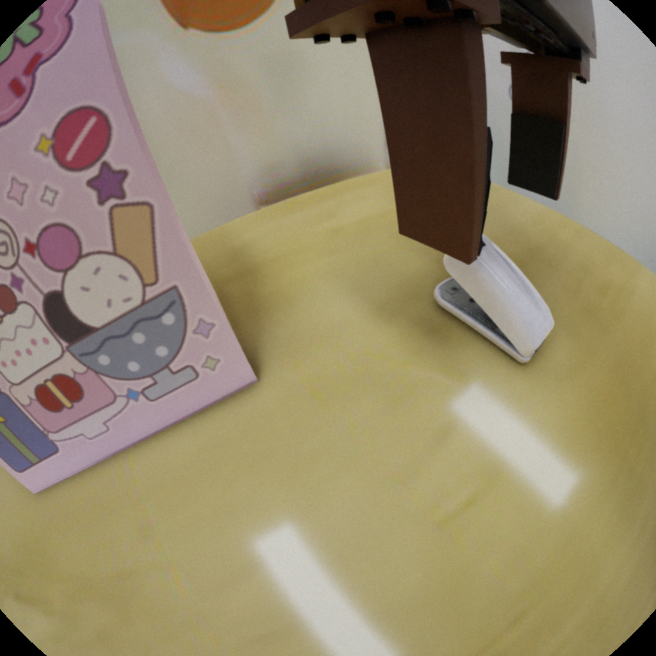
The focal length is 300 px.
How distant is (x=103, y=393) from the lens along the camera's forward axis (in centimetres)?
9.0

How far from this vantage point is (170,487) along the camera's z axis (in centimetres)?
9.5

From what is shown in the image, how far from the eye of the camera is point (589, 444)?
81 mm

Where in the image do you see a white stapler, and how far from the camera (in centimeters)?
(499, 296), 10.8 centimeters

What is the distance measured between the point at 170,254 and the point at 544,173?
0.493 feet

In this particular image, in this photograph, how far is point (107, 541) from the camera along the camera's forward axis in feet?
0.25

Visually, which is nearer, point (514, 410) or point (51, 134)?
point (51, 134)

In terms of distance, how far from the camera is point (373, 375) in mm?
122

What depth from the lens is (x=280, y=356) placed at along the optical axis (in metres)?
0.14

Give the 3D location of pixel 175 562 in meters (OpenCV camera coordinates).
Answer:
(-0.055, 0.084, 0.074)

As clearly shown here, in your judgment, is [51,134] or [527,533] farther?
[527,533]

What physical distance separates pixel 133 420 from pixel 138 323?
0.05 metres

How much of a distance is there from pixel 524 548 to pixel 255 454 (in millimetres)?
104

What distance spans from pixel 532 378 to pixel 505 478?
0.158ft

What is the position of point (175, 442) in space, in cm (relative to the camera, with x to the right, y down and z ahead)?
(-6.5, 4.9, 10.8)

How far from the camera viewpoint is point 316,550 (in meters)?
0.08

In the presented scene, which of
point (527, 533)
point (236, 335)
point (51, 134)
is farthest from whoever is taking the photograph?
point (236, 335)

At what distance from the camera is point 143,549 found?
0.248ft
